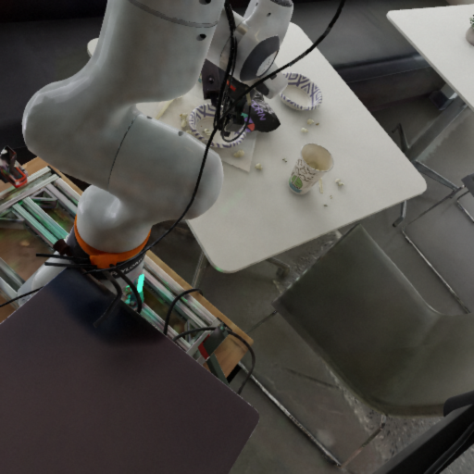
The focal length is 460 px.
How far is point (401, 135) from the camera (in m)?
2.548
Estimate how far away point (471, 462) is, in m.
1.755
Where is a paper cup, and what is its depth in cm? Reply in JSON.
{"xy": [305, 181], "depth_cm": 112.5}
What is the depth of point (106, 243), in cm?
66.0
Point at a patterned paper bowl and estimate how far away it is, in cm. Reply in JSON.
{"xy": [301, 99], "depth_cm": 138.4}
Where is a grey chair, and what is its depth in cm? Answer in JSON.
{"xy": [376, 327], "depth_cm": 142.8}
